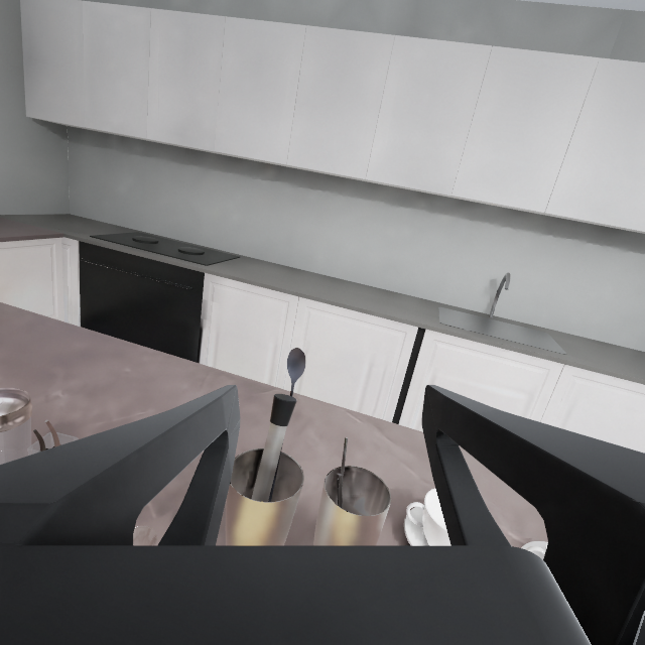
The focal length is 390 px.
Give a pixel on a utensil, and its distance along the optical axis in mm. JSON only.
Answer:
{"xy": [273, 445], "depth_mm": 494}

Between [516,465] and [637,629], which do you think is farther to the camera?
[516,465]

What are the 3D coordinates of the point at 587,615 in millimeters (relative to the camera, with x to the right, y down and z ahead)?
(34, 37, 50)

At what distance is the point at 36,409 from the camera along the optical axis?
30.14 inches

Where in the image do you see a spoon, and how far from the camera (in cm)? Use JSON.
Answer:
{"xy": [297, 355], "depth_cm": 52.0}

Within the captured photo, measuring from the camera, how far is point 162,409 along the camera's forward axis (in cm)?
84.0

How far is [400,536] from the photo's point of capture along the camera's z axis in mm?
636

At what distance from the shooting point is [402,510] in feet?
2.269

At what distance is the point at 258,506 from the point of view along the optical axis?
0.434m

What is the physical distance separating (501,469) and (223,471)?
0.066 meters

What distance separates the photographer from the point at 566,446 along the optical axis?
0.060 metres

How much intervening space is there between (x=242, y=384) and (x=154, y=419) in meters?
0.951

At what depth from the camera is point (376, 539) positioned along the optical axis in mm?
478

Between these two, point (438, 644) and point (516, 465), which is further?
point (516, 465)

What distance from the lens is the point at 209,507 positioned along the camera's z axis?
9.3 cm

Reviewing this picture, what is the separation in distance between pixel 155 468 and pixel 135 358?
3.514 ft

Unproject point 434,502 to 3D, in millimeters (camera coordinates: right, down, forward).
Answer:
(188, 301, 654)

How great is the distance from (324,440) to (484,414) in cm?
79.7
